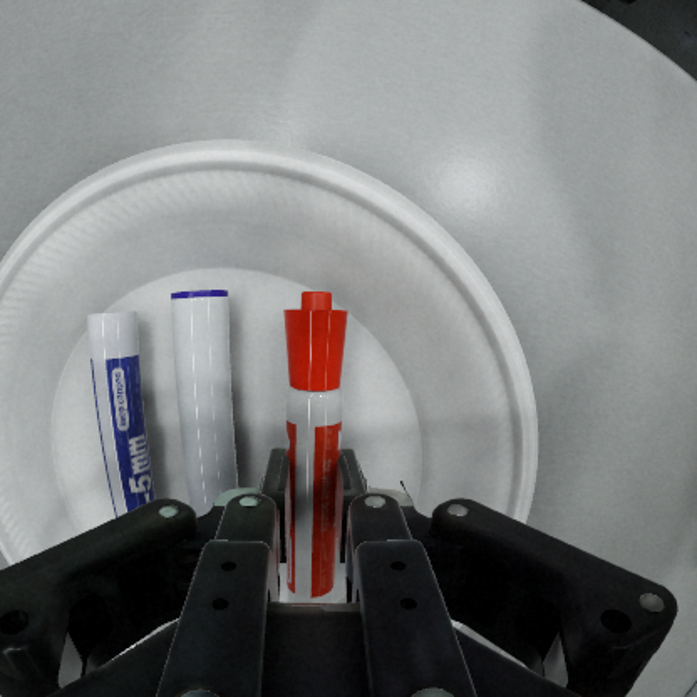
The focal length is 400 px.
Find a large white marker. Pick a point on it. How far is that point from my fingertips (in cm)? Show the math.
Where the fingertips would meet: pixel (312, 475), depth ~ 13.6 cm
Large white marker: pixel (200, 307), depth ~ 11.5 cm
Forward = object depth - fingertip depth = 11.5 - 13.6 = -2.1 cm
Right of the fingertips ~ -3.4 cm
Down from the fingertips ~ -5.4 cm
Straight-line distance = sqrt(forward**2 + right**2 + down**2) = sqrt((-2.1)**2 + (-3.4)**2 + (-5.4)**2) = 6.7 cm
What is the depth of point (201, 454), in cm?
12.6
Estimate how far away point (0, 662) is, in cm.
3.9
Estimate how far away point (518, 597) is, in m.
0.067
